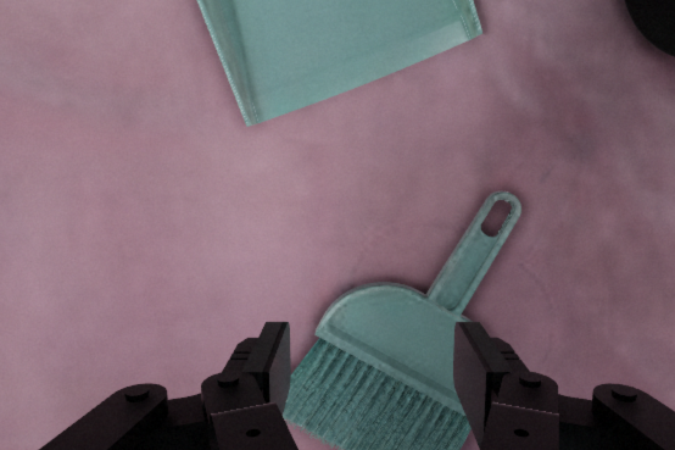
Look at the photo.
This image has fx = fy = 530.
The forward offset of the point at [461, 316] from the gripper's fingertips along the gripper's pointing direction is 15.8 centimetres.
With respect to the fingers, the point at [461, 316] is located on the right.
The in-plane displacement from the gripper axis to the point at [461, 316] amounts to 6.0 centimetres right and 4.6 centimetres down.
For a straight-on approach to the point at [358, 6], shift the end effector 0.3 centimetres left and 13.6 centimetres up.
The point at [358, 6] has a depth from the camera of 30.3 centimetres.
